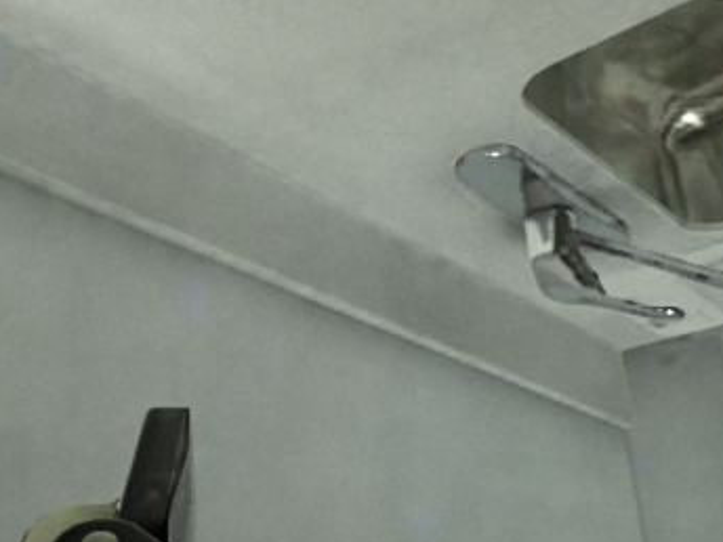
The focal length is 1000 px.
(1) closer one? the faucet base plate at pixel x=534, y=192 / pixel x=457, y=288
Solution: faucet base plate at pixel x=534, y=192
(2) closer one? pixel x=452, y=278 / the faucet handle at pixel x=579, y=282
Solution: faucet handle at pixel x=579, y=282
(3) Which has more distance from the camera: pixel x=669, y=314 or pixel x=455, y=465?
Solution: pixel x=455, y=465
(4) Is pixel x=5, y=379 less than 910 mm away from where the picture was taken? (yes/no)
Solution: yes
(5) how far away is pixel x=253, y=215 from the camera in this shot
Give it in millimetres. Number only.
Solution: 838
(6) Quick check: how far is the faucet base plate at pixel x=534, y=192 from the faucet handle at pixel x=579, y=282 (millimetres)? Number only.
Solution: 88
